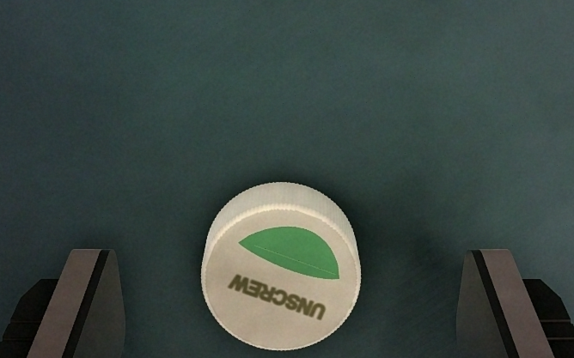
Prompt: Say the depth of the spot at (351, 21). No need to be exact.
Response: approx. 15 cm

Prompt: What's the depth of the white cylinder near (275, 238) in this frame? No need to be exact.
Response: approx. 15 cm

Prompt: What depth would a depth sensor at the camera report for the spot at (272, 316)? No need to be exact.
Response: approx. 15 cm

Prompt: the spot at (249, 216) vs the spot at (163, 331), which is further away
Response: the spot at (163, 331)

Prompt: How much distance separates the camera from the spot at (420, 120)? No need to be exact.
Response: approx. 16 cm

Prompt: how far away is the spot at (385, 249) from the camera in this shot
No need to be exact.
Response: approx. 17 cm

